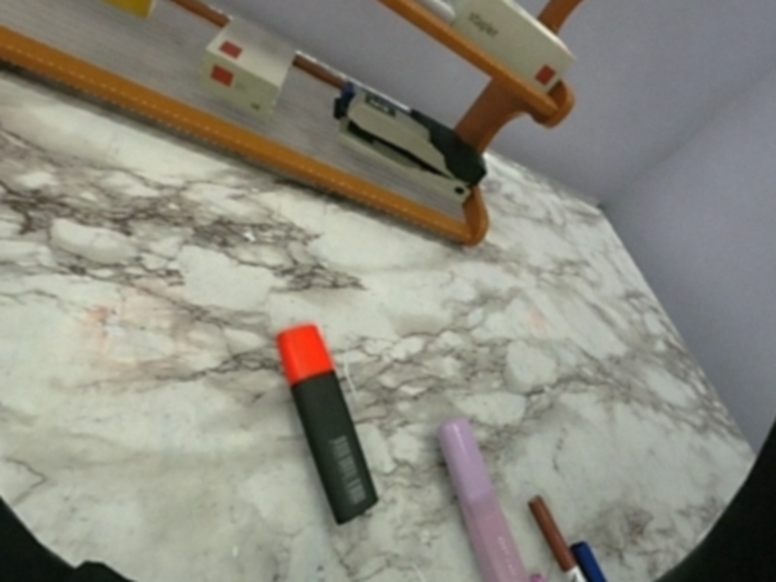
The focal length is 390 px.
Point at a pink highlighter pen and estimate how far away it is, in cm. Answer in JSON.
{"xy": [486, 547], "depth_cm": 21.9}
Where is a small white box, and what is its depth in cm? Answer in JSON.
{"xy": [242, 67], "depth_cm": 30.4}
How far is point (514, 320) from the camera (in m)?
0.40
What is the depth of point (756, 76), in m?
0.65
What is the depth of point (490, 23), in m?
0.32
